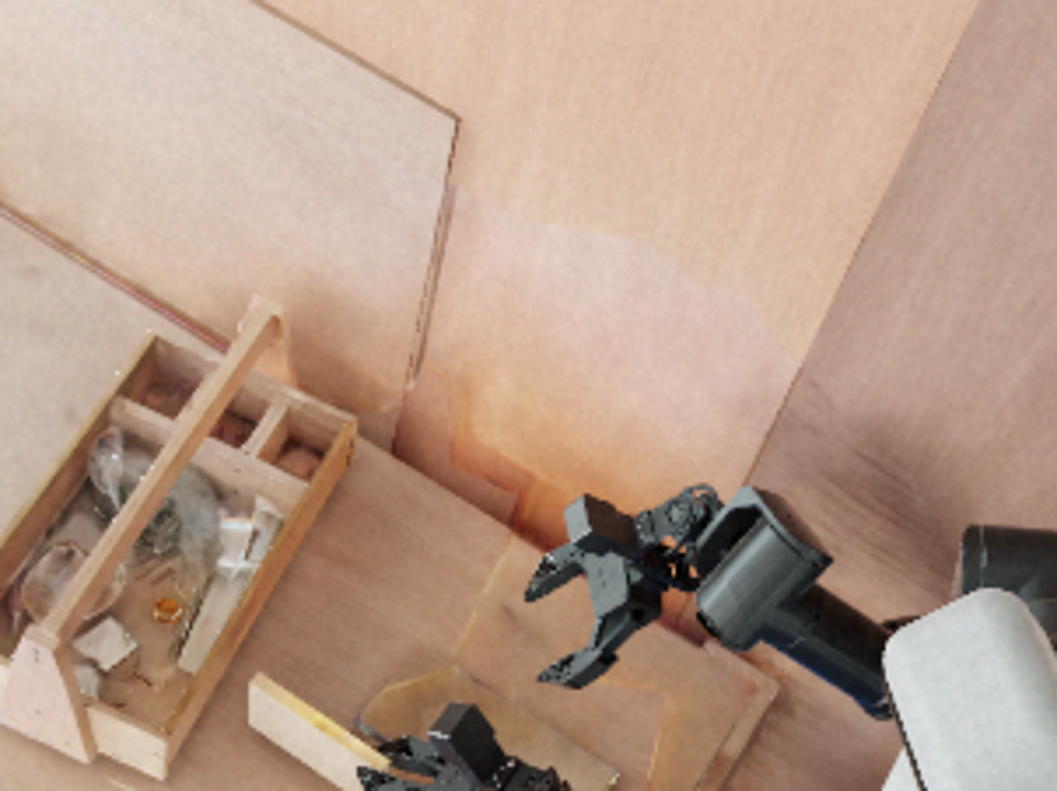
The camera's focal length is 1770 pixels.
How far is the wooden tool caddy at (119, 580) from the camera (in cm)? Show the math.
Real size ≈ 54.3 cm
Endpoints: (28, 736), (283, 305)
Size in pixels = sqrt((283 - 28)^2 + (736 - 305)^2) = 501 px
Depth = focal length * real size / size in pixels = 1770 * 54.3 / 501 = 191.8 cm
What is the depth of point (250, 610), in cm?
192.7
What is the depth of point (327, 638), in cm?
198.8
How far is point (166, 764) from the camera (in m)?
1.834
